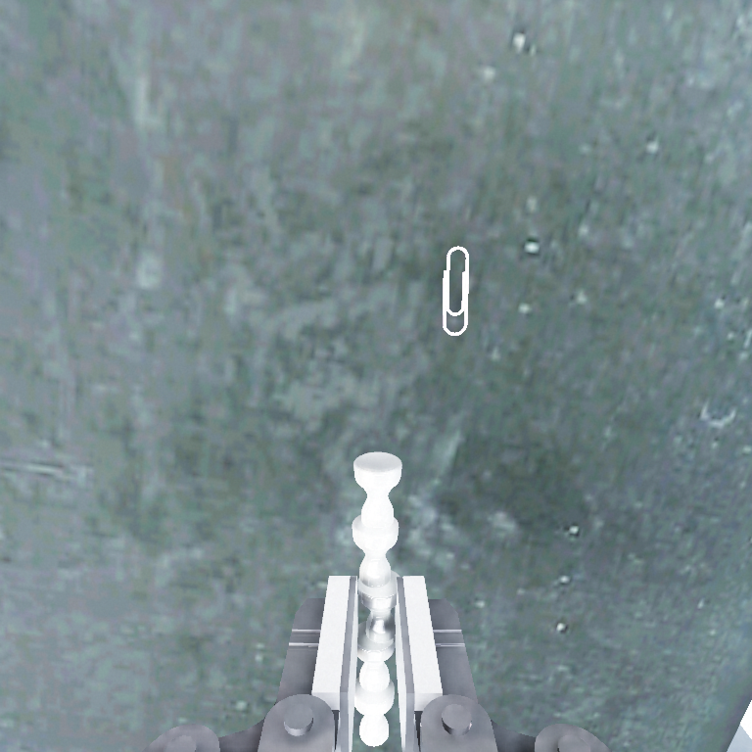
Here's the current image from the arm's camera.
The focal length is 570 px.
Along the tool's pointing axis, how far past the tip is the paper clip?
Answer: 6.2 centimetres from the fingertips.
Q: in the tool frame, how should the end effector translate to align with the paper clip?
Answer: Approximately 2.7 centimetres right and 7.3 centimetres up.
